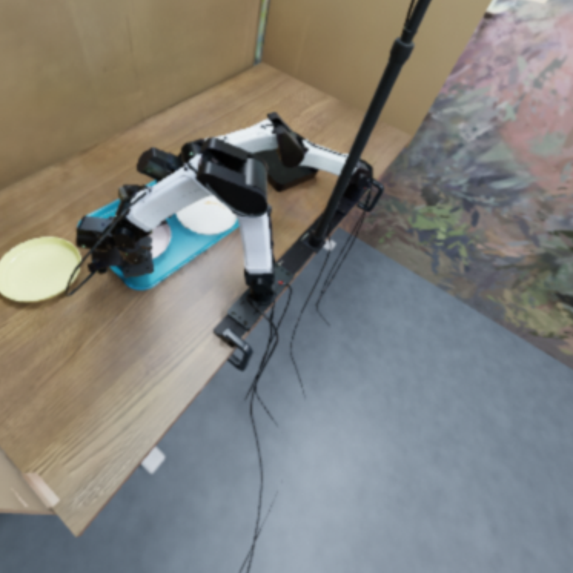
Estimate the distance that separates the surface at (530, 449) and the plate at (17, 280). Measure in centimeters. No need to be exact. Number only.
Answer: 200
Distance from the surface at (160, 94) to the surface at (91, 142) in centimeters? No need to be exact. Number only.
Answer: 31
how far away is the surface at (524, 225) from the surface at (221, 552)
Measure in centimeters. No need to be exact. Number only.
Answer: 167
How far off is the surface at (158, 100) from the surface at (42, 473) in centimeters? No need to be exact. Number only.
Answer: 115
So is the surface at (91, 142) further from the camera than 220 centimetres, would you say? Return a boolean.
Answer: false
